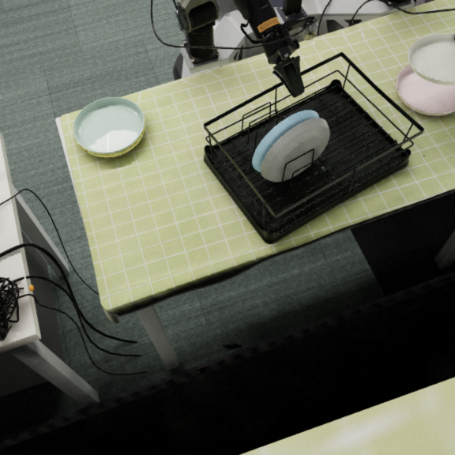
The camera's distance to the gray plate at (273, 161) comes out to 3.7 feet.
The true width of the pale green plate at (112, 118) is 0.6 feet.
